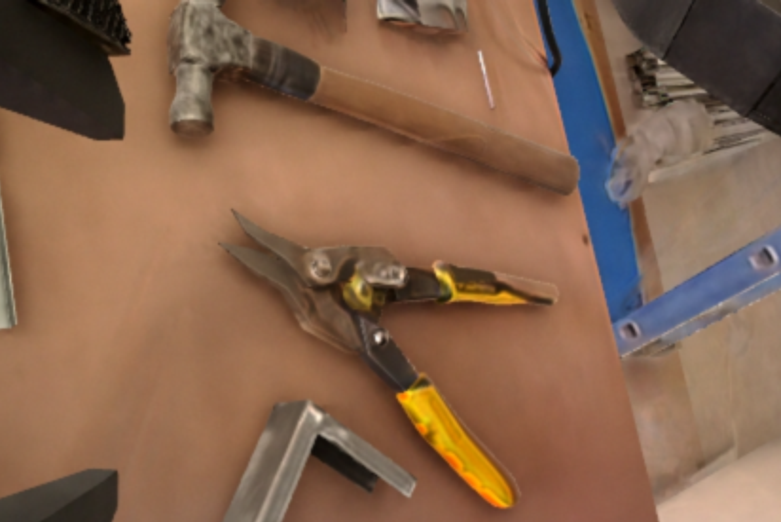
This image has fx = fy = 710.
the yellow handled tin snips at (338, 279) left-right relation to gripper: Right
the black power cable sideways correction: Right 6.0 in
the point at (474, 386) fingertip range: 11.4 in
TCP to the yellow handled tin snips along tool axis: 7.3 in
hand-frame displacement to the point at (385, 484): Right 1.7 in / down 4.0 in / forward 8.2 in
